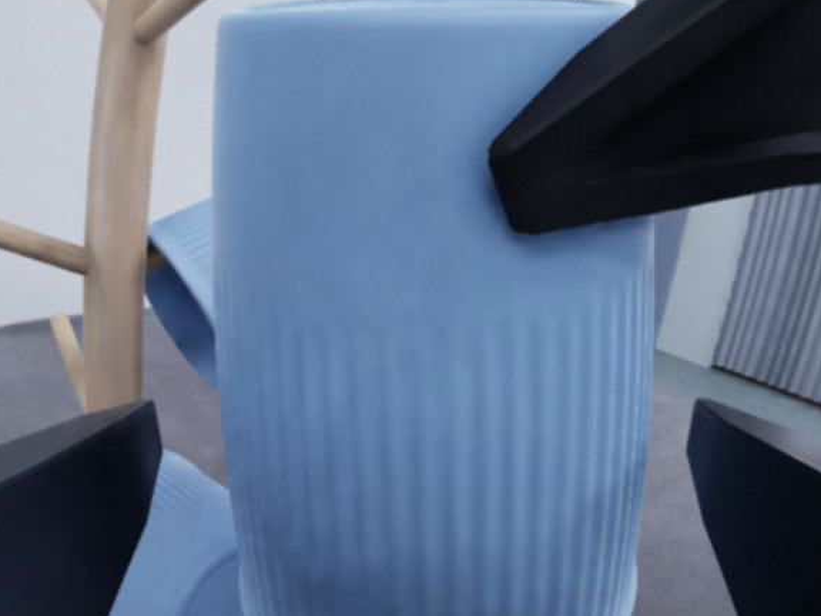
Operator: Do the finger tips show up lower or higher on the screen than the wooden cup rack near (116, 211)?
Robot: lower
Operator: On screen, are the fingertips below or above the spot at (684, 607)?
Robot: above
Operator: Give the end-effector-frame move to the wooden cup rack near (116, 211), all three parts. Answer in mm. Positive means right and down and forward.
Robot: [-109, -16, 121]
